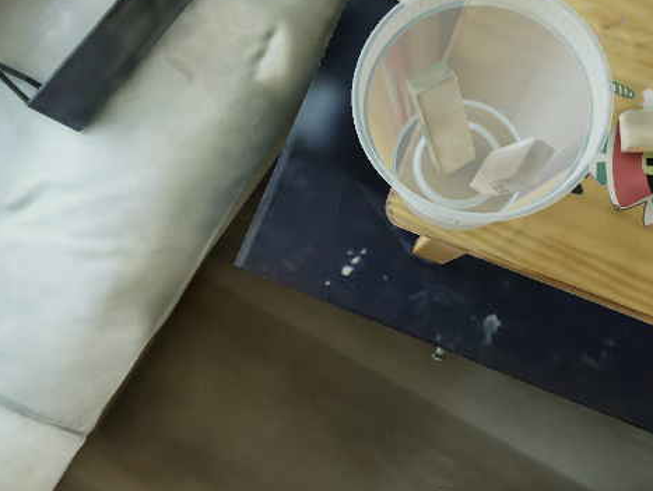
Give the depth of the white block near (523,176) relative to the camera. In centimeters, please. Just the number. 37.2
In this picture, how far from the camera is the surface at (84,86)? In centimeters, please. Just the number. 105.1
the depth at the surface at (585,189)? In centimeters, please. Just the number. 44.5
